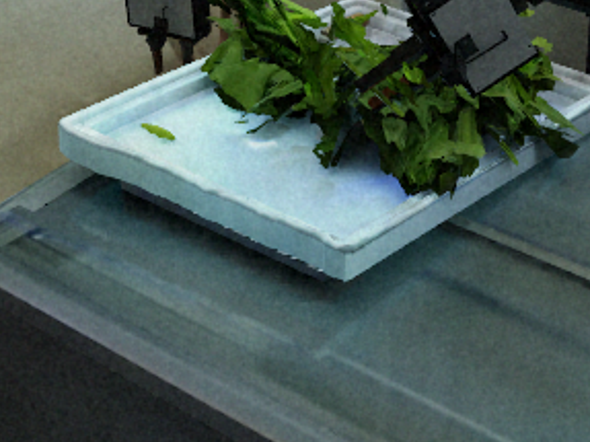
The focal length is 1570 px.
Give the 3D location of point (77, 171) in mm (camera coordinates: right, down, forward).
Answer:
(-278, -63, 1998)

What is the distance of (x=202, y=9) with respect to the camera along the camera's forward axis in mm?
2570

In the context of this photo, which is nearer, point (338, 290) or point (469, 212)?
point (338, 290)

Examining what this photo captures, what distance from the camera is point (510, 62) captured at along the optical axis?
5.422ft

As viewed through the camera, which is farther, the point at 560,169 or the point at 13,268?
the point at 560,169

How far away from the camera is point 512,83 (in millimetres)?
1935

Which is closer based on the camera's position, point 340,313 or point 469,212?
point 340,313

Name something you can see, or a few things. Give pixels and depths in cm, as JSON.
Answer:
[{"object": "green leafy stalk", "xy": [262, 27], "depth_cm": 175.7}]

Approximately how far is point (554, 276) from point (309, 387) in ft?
1.104

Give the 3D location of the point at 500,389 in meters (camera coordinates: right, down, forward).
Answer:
(0.211, 0.173, 1.635)

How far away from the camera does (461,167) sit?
1.806 meters

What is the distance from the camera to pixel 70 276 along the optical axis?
1819mm

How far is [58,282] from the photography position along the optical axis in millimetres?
1810

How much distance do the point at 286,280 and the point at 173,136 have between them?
27.5 centimetres

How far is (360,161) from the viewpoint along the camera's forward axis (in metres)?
1.936

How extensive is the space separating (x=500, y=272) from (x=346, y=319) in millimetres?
197

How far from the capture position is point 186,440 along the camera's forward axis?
169.8 cm

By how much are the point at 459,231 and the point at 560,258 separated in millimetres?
130
